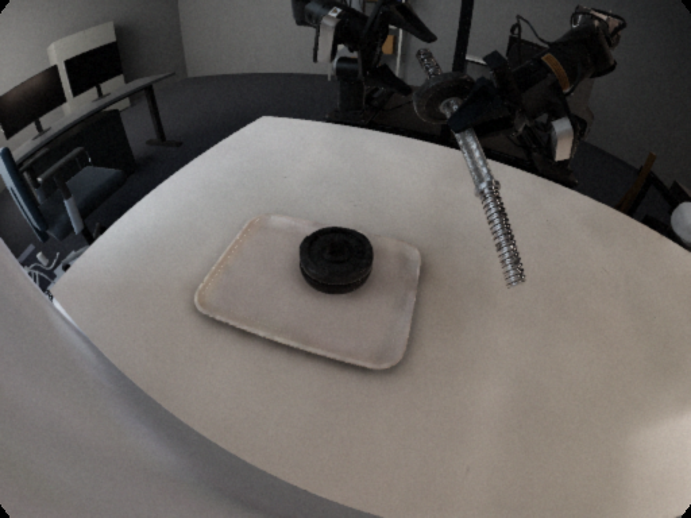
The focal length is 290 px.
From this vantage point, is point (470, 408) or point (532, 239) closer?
point (470, 408)

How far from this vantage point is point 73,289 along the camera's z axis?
13.11 inches

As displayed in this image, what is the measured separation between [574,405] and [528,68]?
0.401 meters

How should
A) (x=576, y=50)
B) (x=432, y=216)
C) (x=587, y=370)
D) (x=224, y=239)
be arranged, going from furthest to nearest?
(x=432, y=216) > (x=224, y=239) > (x=587, y=370) > (x=576, y=50)

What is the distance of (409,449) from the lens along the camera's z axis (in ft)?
0.756

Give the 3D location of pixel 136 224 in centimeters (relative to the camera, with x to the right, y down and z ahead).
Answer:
(-38.6, -6.4, 44.3)

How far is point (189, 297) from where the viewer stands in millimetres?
342

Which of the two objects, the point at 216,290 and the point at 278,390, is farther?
the point at 216,290

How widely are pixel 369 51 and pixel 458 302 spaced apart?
0.387 metres

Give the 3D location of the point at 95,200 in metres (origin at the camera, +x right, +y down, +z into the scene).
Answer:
(-1.187, -0.278, 1.007)

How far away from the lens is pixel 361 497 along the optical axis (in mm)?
199

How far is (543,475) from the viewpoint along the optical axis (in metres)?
0.194

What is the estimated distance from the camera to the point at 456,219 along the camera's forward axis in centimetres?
46.8

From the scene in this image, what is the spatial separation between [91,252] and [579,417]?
2.573 feet

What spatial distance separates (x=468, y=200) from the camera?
0.511 metres

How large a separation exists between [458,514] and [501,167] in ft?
2.278

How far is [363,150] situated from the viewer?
63.1 centimetres
